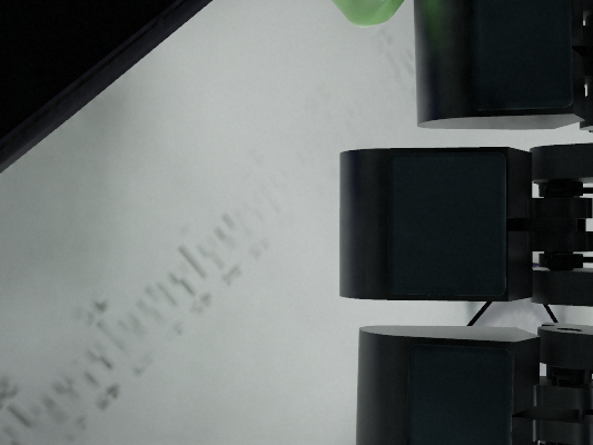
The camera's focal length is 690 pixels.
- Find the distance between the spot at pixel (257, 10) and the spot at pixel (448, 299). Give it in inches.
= 3.6
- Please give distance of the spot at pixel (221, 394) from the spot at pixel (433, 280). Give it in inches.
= 3.3
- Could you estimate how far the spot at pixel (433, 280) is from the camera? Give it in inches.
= 4.2
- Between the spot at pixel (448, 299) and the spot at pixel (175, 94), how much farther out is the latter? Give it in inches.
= 2.0
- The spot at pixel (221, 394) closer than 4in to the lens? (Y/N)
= N
